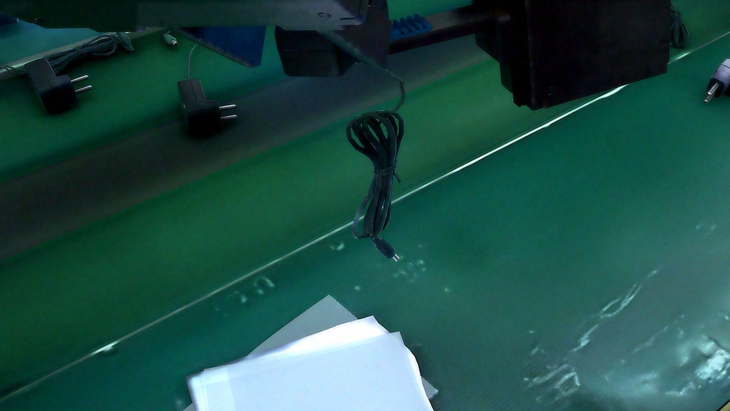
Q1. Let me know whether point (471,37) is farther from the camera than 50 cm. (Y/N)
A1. Y

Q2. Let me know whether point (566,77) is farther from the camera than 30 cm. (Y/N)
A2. Y

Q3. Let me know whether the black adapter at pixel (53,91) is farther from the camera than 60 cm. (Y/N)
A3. Y

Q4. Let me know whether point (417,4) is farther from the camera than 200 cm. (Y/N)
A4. N

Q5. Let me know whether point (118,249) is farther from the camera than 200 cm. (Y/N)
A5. N

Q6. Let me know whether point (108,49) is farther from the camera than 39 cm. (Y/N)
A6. Y

